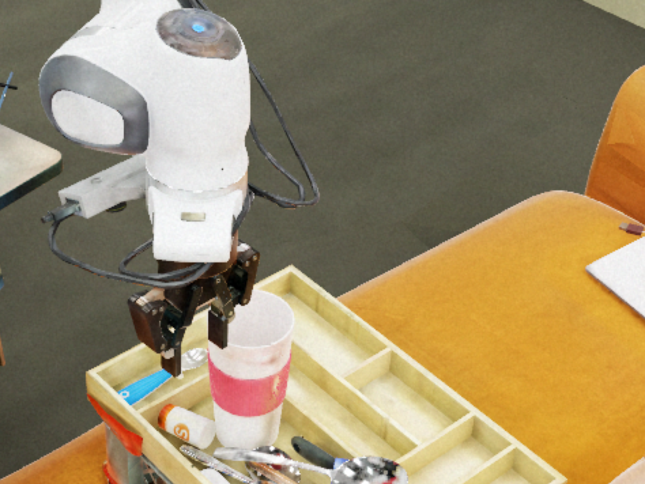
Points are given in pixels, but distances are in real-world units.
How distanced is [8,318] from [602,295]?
3.703ft

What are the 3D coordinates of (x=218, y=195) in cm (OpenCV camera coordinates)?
(-8.8, -4.0, 123.0)

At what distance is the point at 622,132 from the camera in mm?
2220

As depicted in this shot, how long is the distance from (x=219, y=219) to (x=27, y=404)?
4.308ft

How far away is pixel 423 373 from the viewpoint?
1.64 metres

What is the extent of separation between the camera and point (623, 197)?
2227mm

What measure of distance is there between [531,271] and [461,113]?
4.076 ft

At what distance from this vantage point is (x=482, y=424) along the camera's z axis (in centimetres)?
158.7

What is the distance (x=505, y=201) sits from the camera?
116.69 inches

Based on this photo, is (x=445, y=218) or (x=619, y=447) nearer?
(x=619, y=447)

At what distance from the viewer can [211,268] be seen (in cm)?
128.5

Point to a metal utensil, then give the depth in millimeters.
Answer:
[355,481], 1480 millimeters

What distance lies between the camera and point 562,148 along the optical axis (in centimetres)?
313.4

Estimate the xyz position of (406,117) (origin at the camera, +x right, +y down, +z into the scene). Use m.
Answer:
(0.184, -0.274, 3.220)

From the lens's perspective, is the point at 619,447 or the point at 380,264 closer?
the point at 619,447

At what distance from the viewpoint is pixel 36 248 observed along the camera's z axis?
2.79 metres

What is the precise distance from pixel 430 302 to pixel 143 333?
0.73 meters
